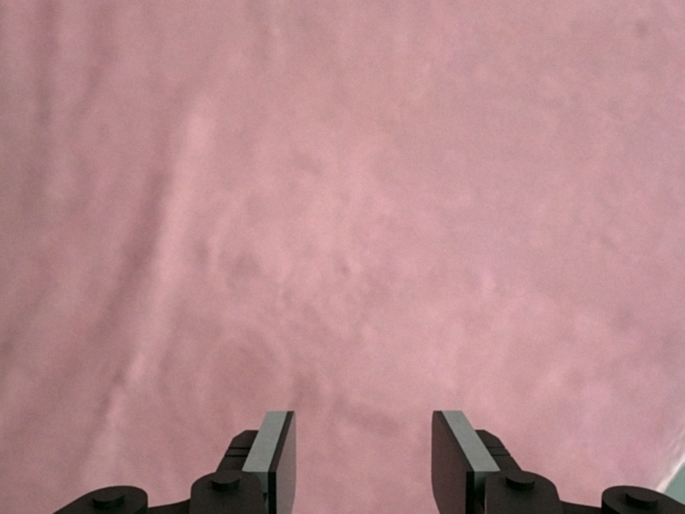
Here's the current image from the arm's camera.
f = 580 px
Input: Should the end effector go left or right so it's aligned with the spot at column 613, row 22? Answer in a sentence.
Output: With respect to the fingers, the spot at column 613, row 22 is located on the right.
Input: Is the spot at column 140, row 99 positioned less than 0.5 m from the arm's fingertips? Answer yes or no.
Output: yes
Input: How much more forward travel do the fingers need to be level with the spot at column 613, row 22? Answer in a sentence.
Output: The forward offset of the spot at column 613, row 22 from the gripper's fingertips along the gripper's axis is 0.17 m.
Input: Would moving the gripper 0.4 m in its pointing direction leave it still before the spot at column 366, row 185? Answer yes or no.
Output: no
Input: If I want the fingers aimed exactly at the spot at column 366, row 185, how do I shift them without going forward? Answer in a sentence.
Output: In the plane normal to the approach direction, the tool must move to align with the spot at column 366, row 185 by 0.01 m to the right and 0.07 m up.
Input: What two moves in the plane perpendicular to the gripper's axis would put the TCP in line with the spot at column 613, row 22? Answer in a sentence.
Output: To center the spot at column 613, row 22 on the tool axis, the gripper moves 0.13 m to the right and 0.16 m up.
